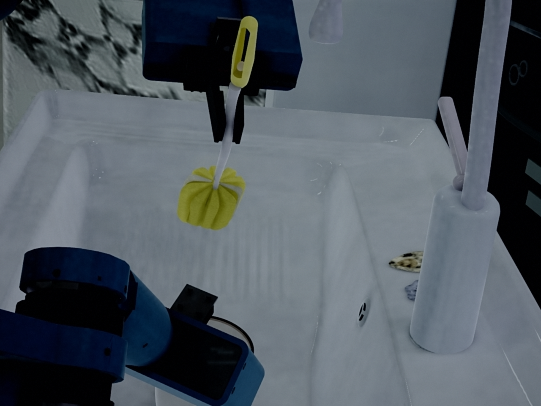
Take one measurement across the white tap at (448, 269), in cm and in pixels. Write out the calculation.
Actual span ≈ 4.8 cm
Edge pixels: (421, 264), (486, 277)
Span in the image = √((486 - 421)² + (277 - 264)²) = 66 px
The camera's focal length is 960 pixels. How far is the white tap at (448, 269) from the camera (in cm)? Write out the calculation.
Depth = focal length · actual span / span in the image = 960 · 4.8 / 66 = 69.8 cm
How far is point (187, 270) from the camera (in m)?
0.989
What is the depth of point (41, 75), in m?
1.674
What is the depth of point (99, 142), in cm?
107.7
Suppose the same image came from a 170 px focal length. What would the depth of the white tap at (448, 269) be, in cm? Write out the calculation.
Depth = focal length · actual span / span in the image = 170 · 4.8 / 66 = 12.4 cm
